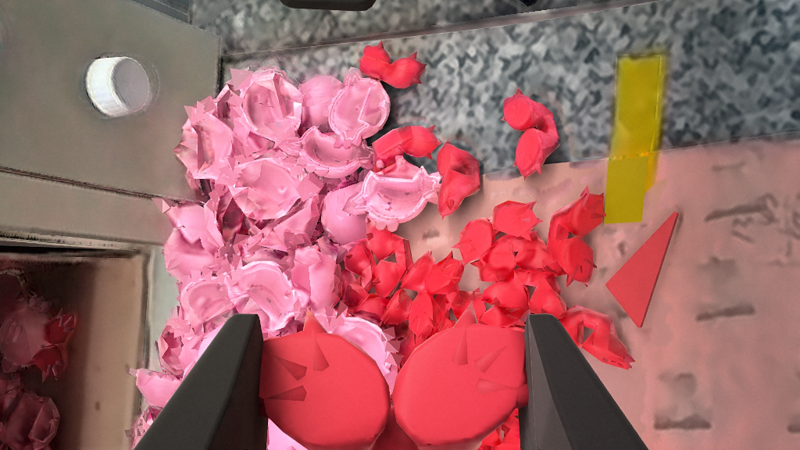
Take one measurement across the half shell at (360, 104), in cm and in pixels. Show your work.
True size ≈ 3.5 cm
Edges: (333, 147), (377, 79)
Size in the image = √((377 − 333)² + (147 − 79)²) = 81 px
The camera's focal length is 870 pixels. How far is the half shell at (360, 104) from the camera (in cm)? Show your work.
Distance = focal length × true size / size in the image = 870 × 3.5 / 81 = 37.6 cm
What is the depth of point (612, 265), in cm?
31.0
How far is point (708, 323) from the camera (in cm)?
29.0
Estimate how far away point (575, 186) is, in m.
0.323
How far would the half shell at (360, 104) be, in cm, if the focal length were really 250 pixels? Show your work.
Distance = focal length × true size / size in the image = 250 × 3.5 / 81 = 10.8 cm
